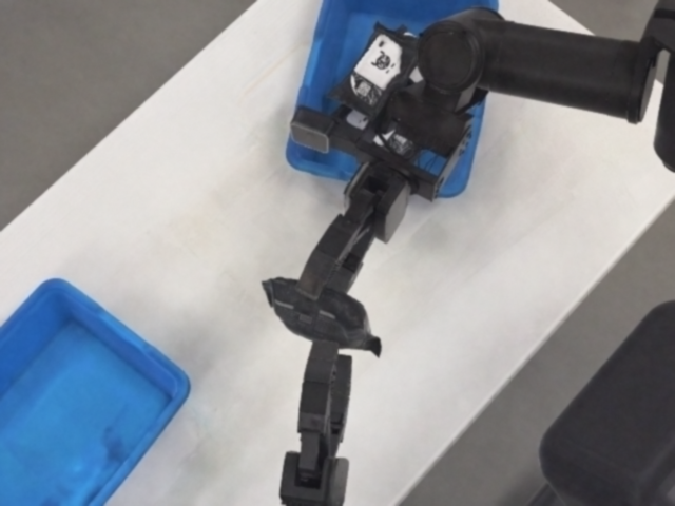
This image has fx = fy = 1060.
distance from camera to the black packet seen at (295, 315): 1.05 m.
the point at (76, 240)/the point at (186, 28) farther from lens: The point at (186, 28).
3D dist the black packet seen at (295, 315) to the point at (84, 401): 0.42 m.
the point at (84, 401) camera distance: 1.34 m.
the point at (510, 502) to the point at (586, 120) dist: 0.86 m.
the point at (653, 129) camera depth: 1.45 m.
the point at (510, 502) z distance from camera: 2.02 m.
